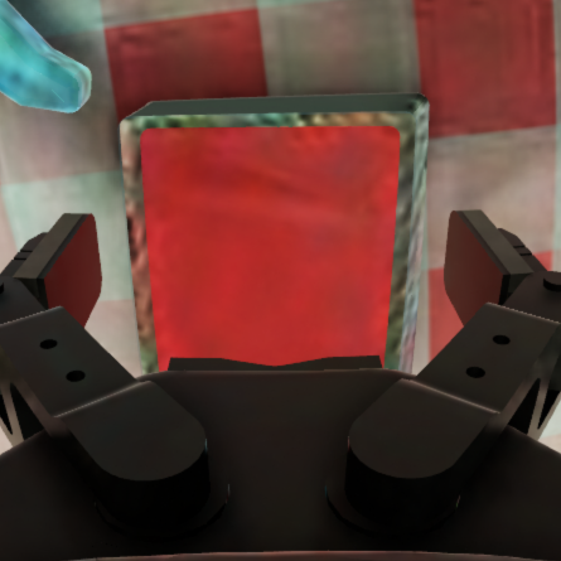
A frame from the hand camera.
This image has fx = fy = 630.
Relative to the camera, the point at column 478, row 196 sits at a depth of 17 centimeters.
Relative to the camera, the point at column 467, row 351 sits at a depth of 8 centimeters.
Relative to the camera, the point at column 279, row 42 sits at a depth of 15 centimeters.
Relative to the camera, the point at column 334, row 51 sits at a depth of 15 centimeters.
